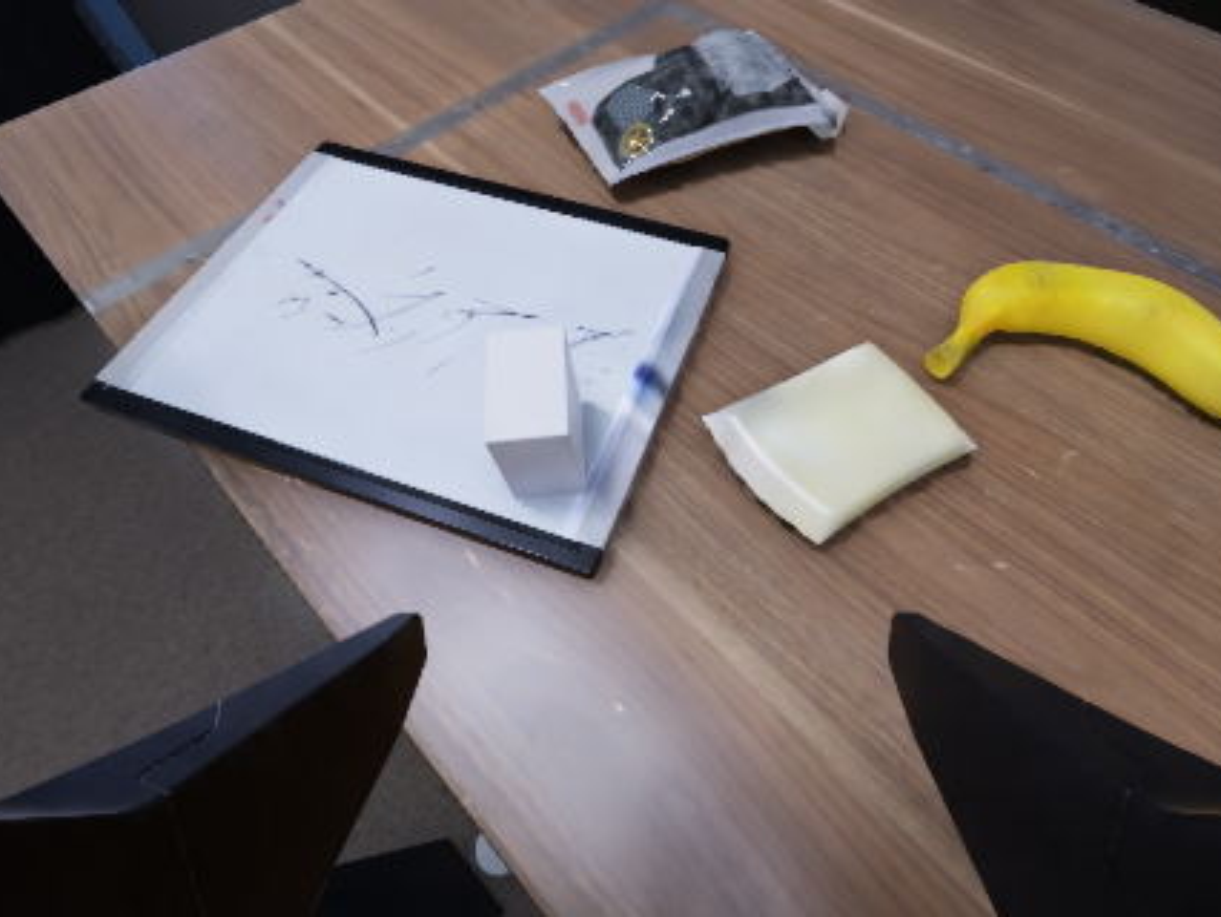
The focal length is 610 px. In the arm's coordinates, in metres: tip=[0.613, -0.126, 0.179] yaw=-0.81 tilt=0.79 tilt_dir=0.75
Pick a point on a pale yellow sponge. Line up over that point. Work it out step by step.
Pale yellow sponge: at (826, 431)
Where the gripper would land: (662, 715)
Gap right in the picture ≈ 0.076 m
Gap up in the picture ≈ 0.121 m
Picture right, in the arm's axes = (cos(yaw), sin(yaw)) = (cos(-0.81), sin(-0.81)) = (0.689, -0.724)
Picture up, in the arm's axes = (-sin(yaw), cos(yaw)) = (0.724, 0.689)
Move = gap right × picture right + gap up × picture up = 0.076 × (0.689, -0.724) + 0.121 × (0.724, 0.689) = (0.140, 0.028) m
New position = tip + move = (0.613, -0.126) + (0.140, 0.028) = (0.753, -0.098) m
Length of the move = √(0.140² + 0.028²) = 0.143 m
Already lined up (within 0.02 m)? 0.143 ≥ 0.02, so no
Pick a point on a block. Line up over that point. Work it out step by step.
Block: at (543, 448)
Where the gripper would land: (662, 715)
Gap right in the picture ≈ -0.046 m
Gap up in the picture ≈ 0.091 m
Picture right, in the arm's axes = (cos(yaw), sin(yaw)) = (cos(-0.81), sin(-0.81)) = (0.689, -0.724)
Picture up, in the arm's axes = (-sin(yaw), cos(yaw)) = (0.724, 0.689)
Move = gap right × picture right + gap up × picture up = -0.046 × (0.689, -0.724) + 0.091 × (0.724, 0.689) = (0.034, 0.096) m
New position = tip + move = (0.613, -0.126) + (0.034, 0.096) = (0.647, -0.030) m
Length of the move = √(0.034² + 0.096²) = 0.102 m
Already lined up (within 0.02 m)? 0.102 ≥ 0.02, so no
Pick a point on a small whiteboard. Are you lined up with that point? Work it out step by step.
Small whiteboard: at (316, 353)
Where the gripper would land: (662, 715)
Gap right in the picture ≈ -0.179 m
Gap up in the picture ≈ 0.173 m
Picture right, in the arm's axes = (cos(yaw), sin(yaw)) = (cos(-0.81), sin(-0.81)) = (0.689, -0.724)
Picture up, in the arm's axes = (-sin(yaw), cos(yaw)) = (0.724, 0.689)
Move = gap right × picture right + gap up × picture up = -0.179 × (0.689, -0.724) + 0.173 × (0.724, 0.689) = (0.002, 0.249) m
New position = tip + move = (0.613, -0.126) + (0.002, 0.249) = (0.615, 0.123) m
Length of the move = √(0.002² + 0.249²) = 0.249 m
Lined up (within 0.02 m)? 0.249 ≥ 0.02, so no
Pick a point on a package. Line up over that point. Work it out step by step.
Package: at (738, 78)
Where the gripper would land: (662, 715)
Gap right in the picture ≈ 0.046 m
Gap up in the picture ≈ 0.354 m
Picture right, in the arm's axes = (cos(yaw), sin(yaw)) = (cos(-0.81), sin(-0.81)) = (0.689, -0.724)
Picture up, in the arm's axes = (-sin(yaw), cos(yaw)) = (0.724, 0.689)
Move = gap right × picture right + gap up × picture up = 0.046 × (0.689, -0.724) + 0.354 × (0.724, 0.689) = (0.288, 0.211) m
New position = tip + move = (0.613, -0.126) + (0.288, 0.211) = (0.901, 0.085) m
Length of the move = √(0.288² + 0.211²) = 0.357 m
Already lined up (within 0.02 m)? 0.357 ≥ 0.02, so no
